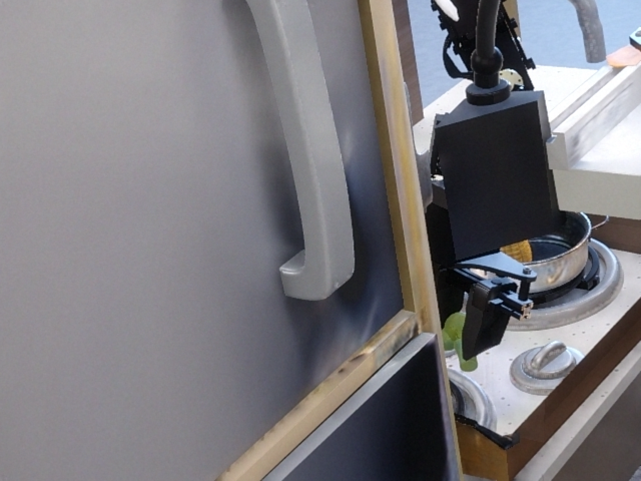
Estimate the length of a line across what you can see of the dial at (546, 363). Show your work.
Physical size ≈ 3.5 cm
Edges: (525, 372), (571, 353)
Apparent size = √((571 − 525)² + (372 − 353)²) = 50 px
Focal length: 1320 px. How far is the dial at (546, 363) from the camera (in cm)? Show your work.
Distance = focal length × physical size ÷ apparent size = 1320 × 3.5 ÷ 50 = 92.4 cm
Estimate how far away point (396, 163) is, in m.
0.639
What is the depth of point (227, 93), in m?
0.546
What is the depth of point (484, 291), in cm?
79.5
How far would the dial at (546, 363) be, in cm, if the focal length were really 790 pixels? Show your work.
Distance = focal length × physical size ÷ apparent size = 790 × 3.5 ÷ 50 = 55.3 cm
